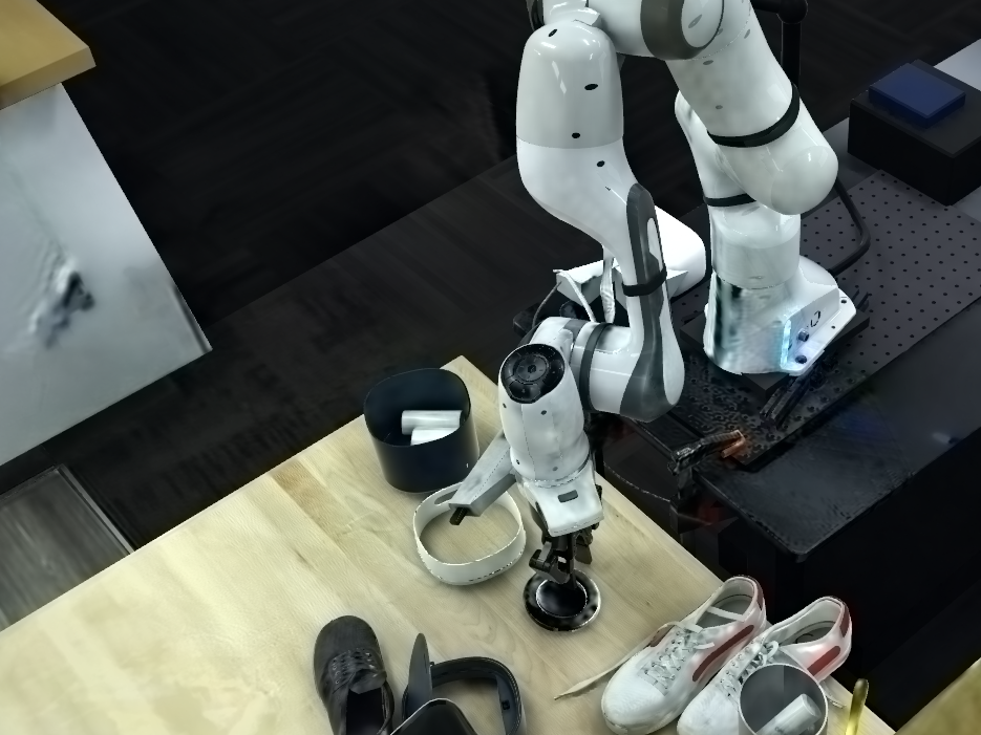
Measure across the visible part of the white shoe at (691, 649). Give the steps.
Actual size ≈ 23.7 cm
Opposite edges: (611, 729), (758, 584)
Apparent size = √((758 − 611)² + (729 − 584)²) = 206 px
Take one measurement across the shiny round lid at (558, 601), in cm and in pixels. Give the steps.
Actual size ≈ 9.2 cm
Opposite edges: (523, 605), (600, 597)
Apparent size = √((600 − 523)² + (605 − 597)²) = 77 px
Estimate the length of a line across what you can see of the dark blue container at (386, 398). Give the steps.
Actual size ≈ 16.3 cm
Opposite edges: (408, 371), (437, 489)
Apparent size = √((437 − 408)² + (489 − 371)²) = 122 px
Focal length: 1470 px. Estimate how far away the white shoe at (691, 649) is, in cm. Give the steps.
Depth = focal length × actual size ÷ apparent size = 1470 × 23.7 ÷ 206 = 169.1 cm
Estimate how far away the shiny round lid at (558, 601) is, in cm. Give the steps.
Depth = focal length × actual size ÷ apparent size = 1470 × 9.2 ÷ 77 = 175.6 cm
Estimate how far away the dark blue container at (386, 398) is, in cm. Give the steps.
Depth = focal length × actual size ÷ apparent size = 1470 × 16.3 ÷ 122 = 196.4 cm
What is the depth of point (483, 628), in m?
1.765
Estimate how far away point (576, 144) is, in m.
1.463
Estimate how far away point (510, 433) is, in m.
1.565
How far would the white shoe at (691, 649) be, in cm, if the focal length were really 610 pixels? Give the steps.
Depth = focal length × actual size ÷ apparent size = 610 × 23.7 ÷ 206 = 70.2 cm
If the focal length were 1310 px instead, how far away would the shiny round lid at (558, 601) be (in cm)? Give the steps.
Depth = focal length × actual size ÷ apparent size = 1310 × 9.2 ÷ 77 = 156.5 cm
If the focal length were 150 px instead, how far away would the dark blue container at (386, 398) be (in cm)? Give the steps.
Depth = focal length × actual size ÷ apparent size = 150 × 16.3 ÷ 122 = 20.0 cm
